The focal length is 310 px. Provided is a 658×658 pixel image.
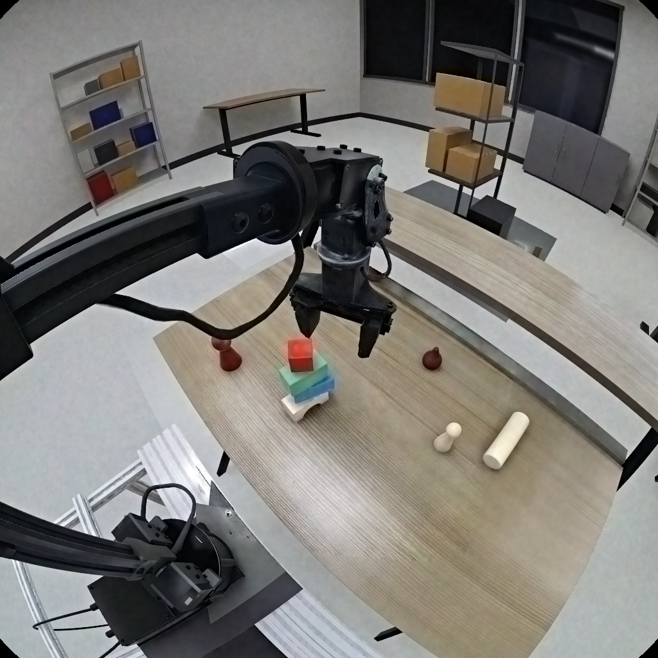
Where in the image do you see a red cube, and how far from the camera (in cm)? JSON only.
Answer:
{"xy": [301, 358], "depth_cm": 35.7}

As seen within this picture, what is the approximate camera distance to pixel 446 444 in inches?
14.62

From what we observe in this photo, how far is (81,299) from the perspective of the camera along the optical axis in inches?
2.95

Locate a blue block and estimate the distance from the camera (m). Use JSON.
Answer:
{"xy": [304, 394], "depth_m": 0.406}

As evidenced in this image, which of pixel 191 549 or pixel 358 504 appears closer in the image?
pixel 191 549

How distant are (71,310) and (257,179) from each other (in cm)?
9.3

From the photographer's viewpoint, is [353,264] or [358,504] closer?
[353,264]

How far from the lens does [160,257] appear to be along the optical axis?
0.314 ft

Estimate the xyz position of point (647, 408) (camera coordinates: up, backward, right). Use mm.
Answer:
(-108, -255, 434)

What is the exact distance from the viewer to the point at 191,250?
0.347ft

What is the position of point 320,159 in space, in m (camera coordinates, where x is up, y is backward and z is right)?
(0.084, -0.138, -0.004)

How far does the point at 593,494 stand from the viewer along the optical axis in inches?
12.04

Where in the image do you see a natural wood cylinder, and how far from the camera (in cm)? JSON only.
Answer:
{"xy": [497, 450], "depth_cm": 35.2}

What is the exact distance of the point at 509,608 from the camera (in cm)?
22.9

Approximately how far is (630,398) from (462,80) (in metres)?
1.62

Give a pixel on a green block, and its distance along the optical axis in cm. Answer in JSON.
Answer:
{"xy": [320, 372], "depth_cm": 39.0}

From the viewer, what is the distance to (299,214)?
13.1 centimetres

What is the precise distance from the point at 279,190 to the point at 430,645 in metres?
0.46

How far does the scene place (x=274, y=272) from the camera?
0.65 meters

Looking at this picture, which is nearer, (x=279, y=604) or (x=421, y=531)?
(x=279, y=604)

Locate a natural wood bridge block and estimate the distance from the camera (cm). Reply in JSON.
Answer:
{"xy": [290, 409], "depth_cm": 41.0}

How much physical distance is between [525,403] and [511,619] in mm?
331
